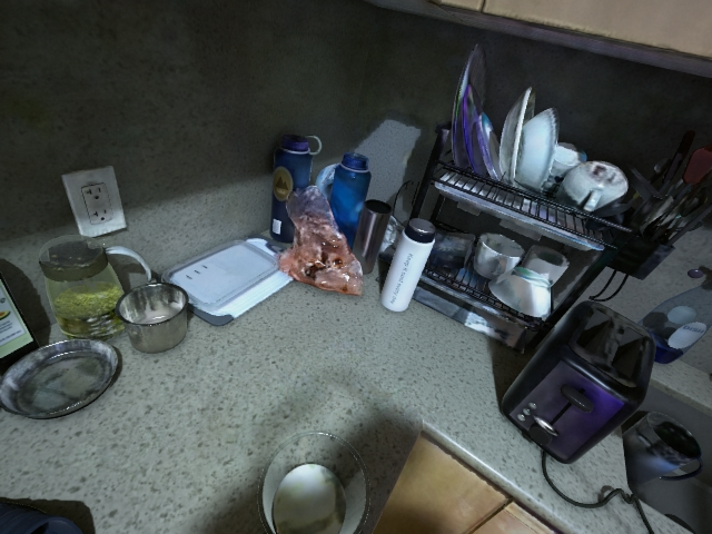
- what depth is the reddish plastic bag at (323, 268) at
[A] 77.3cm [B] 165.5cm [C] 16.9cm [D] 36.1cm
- A
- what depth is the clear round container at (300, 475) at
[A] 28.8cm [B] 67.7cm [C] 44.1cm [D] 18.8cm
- C
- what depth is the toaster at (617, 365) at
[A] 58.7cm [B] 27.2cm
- A
